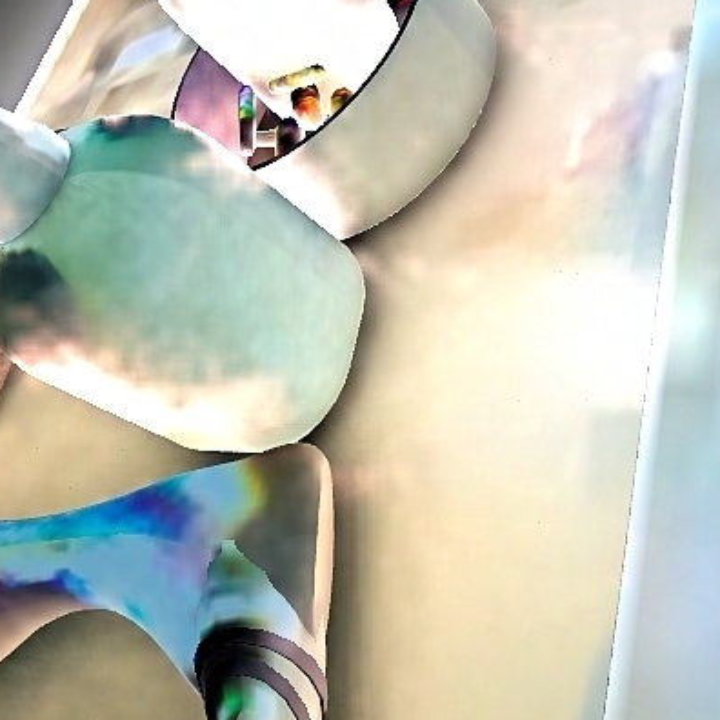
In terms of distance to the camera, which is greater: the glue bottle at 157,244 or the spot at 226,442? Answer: The spot at 226,442.
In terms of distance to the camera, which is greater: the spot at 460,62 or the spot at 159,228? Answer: The spot at 460,62.
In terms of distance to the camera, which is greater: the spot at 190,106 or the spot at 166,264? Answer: The spot at 190,106.
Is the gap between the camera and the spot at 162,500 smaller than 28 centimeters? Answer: Yes.
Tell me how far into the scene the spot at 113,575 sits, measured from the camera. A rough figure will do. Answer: 16 centimeters.
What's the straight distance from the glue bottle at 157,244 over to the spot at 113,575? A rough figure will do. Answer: 7 centimeters.
